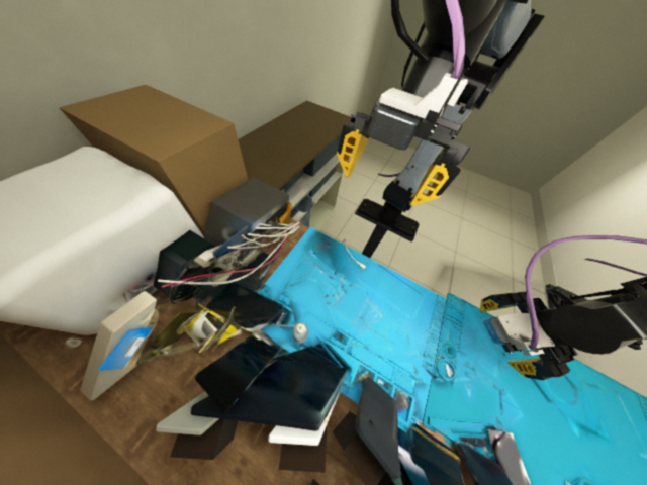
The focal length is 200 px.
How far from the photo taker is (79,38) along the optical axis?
0.425 meters

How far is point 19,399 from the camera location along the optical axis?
11.48 inches

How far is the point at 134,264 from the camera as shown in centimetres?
36.8

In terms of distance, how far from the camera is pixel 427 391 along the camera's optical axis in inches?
15.87

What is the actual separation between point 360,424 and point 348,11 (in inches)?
74.45

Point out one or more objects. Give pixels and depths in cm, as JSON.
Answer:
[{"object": "beige package", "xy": [127, 328], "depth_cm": 30.3}, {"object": "solder spool", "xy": [204, 331], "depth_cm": 35.1}, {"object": "dark grey case", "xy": [369, 417], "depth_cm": 28.1}, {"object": "blue silicone mat", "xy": [397, 347], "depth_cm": 44.6}]

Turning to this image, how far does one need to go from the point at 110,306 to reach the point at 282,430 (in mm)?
383

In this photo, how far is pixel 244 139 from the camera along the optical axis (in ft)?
3.015

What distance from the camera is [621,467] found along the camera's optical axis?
37.1 centimetres

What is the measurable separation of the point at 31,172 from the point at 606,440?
3.943 feet

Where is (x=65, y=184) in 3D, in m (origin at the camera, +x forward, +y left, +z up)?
(0.338, 0.447, 0.101)

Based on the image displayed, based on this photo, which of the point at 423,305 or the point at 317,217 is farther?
the point at 317,217

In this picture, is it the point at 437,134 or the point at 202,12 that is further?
the point at 202,12

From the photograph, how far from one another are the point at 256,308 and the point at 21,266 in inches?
13.05

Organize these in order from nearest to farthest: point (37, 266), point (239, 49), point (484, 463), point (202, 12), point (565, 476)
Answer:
point (37, 266) < point (484, 463) < point (565, 476) < point (202, 12) < point (239, 49)

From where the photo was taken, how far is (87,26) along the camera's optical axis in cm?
42.7

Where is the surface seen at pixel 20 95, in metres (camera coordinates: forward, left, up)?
(0.397, 0.615, 0.299)

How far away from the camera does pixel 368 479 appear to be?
0.256 m
